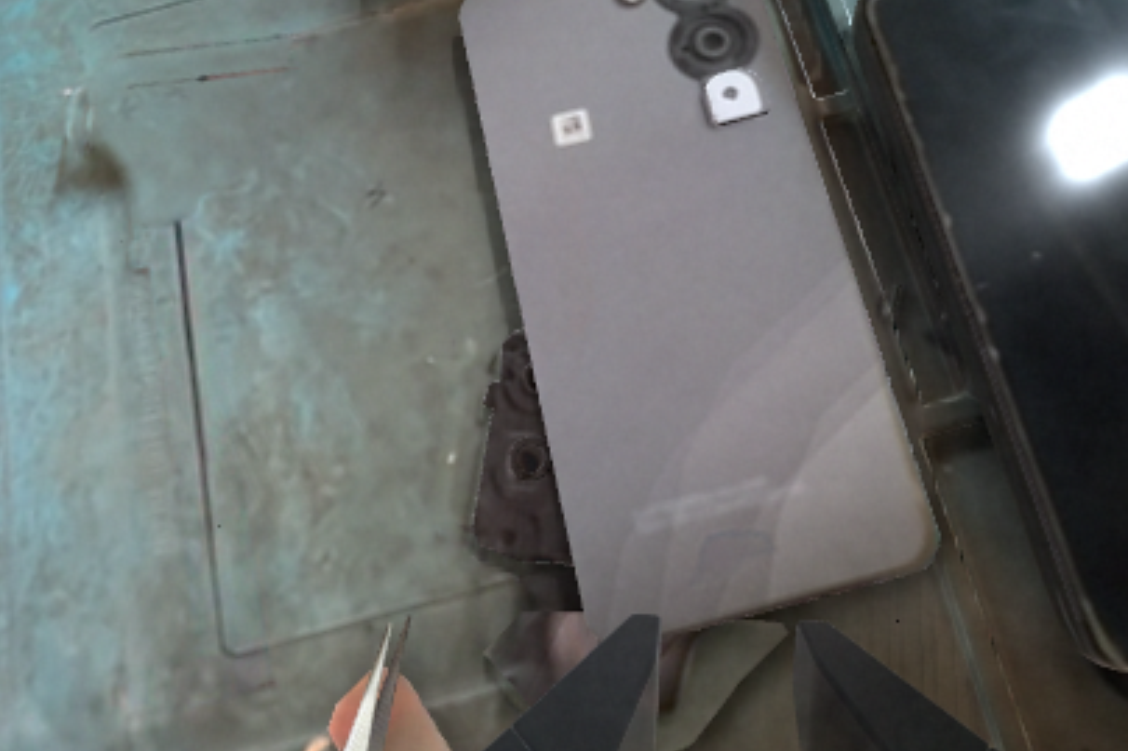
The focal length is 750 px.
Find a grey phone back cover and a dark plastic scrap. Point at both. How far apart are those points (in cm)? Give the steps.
Grey phone back cover: at (783, 406), depth ≈ 15.7 cm
Dark plastic scrap: at (512, 492), depth ≈ 15.9 cm
Gap in the image plane ≈ 6.0 cm
Depth gap = 15.9 - 15.7 = 0.2 cm
Straight-line distance = sqrt(gap in the image plane^2 + depth gap^2) = sqrt(6.0^2 + 0.2^2) = 6.0 cm
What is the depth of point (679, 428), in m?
0.157
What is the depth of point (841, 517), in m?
0.151
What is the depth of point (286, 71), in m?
0.192
